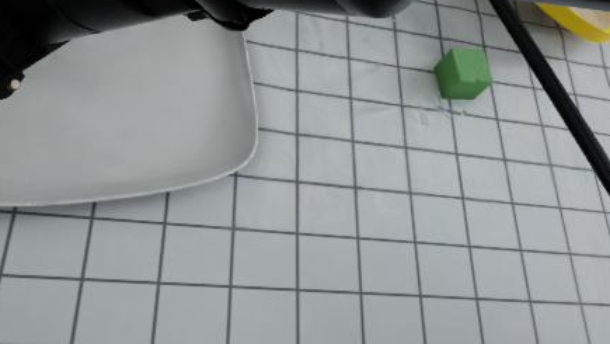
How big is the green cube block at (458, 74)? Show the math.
Real size: about 4.5 cm
Opposite edges: (437, 80), (487, 67)
Size in the image = sqrt((487 - 437)^2 + (80 - 67)^2) = 52 px
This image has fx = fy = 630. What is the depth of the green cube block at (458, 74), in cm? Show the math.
Depth = focal length * real size / size in the image = 630 * 4.5 / 52 = 54.5 cm
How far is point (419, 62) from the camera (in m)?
0.576
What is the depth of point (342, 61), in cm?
54.8
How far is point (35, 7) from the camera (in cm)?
32.5
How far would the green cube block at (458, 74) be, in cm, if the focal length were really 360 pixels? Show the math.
Depth = focal length * real size / size in the image = 360 * 4.5 / 52 = 31.2 cm
